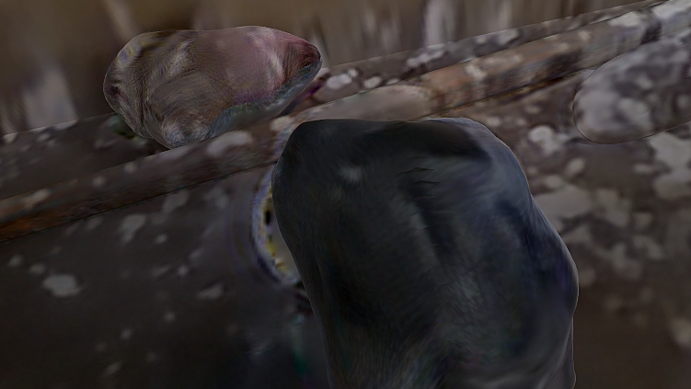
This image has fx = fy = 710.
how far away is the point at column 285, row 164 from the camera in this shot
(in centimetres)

Around 36.2 cm.

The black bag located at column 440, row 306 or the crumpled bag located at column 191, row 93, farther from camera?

The more distant is the crumpled bag.

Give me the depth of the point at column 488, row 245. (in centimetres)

The camera is 27.9 cm from the point at column 488, row 245.

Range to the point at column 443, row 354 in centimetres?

The depth is 28.1 cm.

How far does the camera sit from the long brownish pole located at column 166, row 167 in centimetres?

Somewhere near 61.5 cm.

